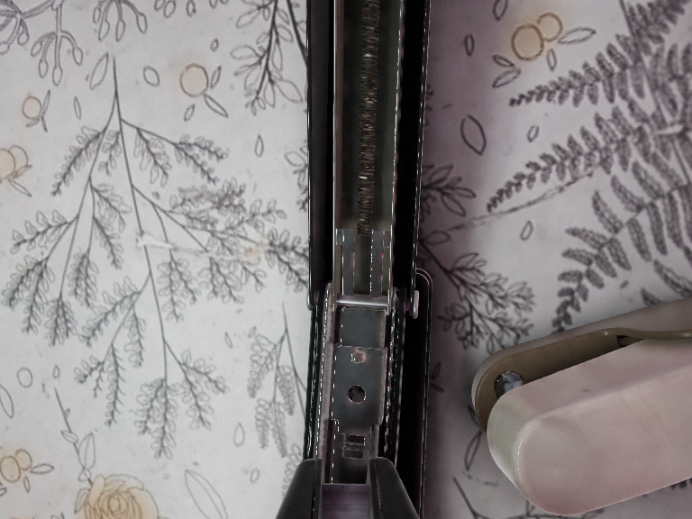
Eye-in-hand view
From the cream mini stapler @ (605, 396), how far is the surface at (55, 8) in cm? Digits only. 18
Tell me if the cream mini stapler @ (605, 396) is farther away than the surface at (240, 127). no
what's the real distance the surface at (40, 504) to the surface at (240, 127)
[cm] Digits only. 14
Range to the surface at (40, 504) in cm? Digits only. 16
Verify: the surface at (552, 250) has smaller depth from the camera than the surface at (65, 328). yes
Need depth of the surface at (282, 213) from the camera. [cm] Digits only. 14
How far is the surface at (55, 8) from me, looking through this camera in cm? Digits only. 14
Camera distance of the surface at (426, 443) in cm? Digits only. 14
